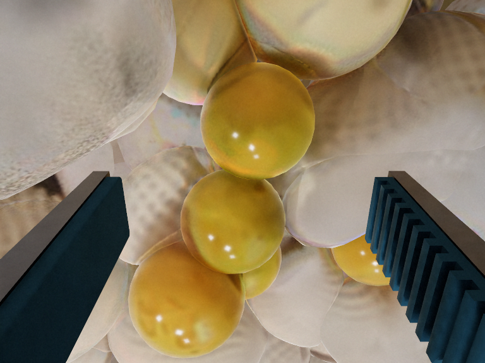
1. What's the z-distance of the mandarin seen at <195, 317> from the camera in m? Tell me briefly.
I'd say 0.172 m.
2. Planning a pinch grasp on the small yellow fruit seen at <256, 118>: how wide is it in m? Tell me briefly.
0.047 m, roughly.
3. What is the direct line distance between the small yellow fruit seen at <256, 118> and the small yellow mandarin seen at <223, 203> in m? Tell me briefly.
Looks like 0.039 m.
